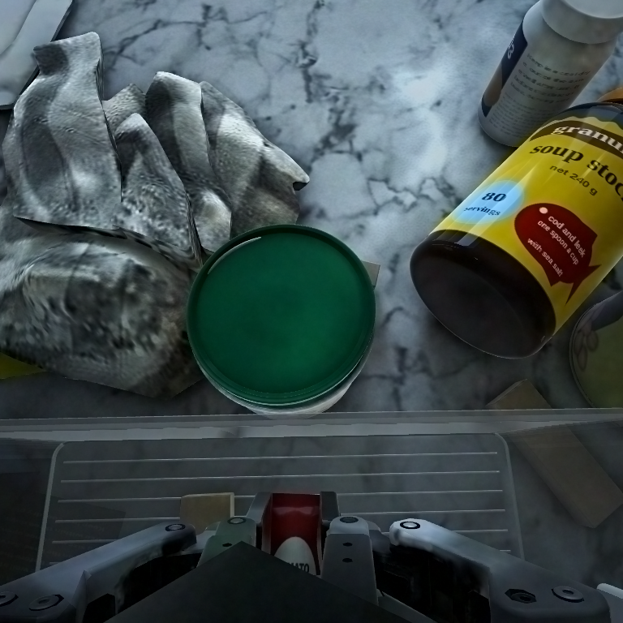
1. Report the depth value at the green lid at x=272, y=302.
8.0 inches
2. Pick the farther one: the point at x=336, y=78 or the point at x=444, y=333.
the point at x=336, y=78
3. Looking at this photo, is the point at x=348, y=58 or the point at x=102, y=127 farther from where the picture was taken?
the point at x=348, y=58
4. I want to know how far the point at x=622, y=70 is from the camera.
13.1 inches
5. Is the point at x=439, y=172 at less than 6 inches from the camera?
no
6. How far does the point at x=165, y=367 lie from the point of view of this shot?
9.1 inches
